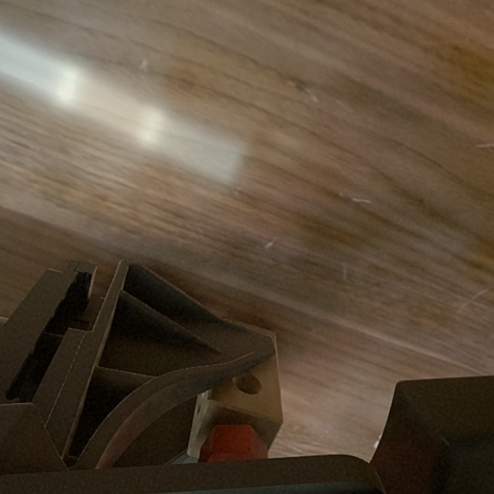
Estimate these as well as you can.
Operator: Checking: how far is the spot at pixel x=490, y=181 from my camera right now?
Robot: The depth is 177 mm.
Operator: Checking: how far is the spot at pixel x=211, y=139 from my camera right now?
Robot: The depth is 166 mm.
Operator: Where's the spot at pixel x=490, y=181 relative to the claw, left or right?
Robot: The answer is right.
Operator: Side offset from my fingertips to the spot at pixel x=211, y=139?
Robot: About 7 mm left.
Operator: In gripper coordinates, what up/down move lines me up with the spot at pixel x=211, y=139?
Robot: Shift 115 mm up.
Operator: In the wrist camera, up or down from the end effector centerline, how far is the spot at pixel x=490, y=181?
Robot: About 97 mm up.
